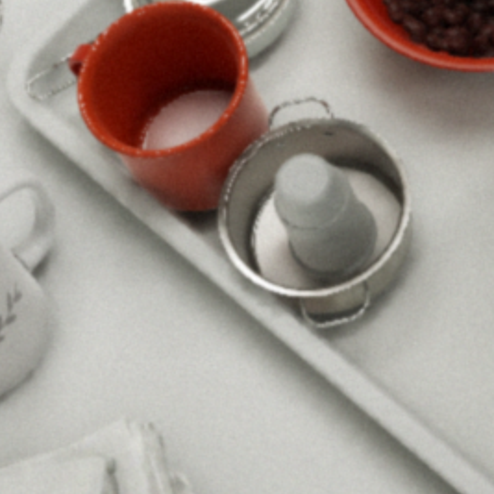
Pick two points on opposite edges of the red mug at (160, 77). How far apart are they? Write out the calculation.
Physical span: about 9.6 cm
Edge pixels: (111, 24), (236, 159)
Span in pixels = sqrt((236 - 111)^2 + (159 - 24)^2) = 184 px
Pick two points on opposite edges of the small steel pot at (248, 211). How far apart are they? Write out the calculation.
Physical span: about 10.0 cm
Edge pixels: (241, 153), (399, 269)
Span in pixels = sqrt((399 - 241)^2 + (269 - 153)^2) = 196 px
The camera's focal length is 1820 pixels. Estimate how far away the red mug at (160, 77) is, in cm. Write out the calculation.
Depth = focal length * physical span / span in pixels = 1820 * 9.6 / 184 = 95.0 cm
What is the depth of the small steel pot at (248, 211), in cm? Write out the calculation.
Depth = focal length * physical span / span in pixels = 1820 * 10.0 / 196 = 92.9 cm
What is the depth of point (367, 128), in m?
0.923
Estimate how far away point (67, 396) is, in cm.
95.1
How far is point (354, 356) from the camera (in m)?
0.906
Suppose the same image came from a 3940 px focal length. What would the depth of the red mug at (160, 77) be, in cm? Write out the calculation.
Depth = focal length * physical span / span in pixels = 3940 * 9.6 / 184 = 205.6 cm
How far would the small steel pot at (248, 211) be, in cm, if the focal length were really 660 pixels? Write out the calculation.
Depth = focal length * physical span / span in pixels = 660 * 10.0 / 196 = 33.7 cm
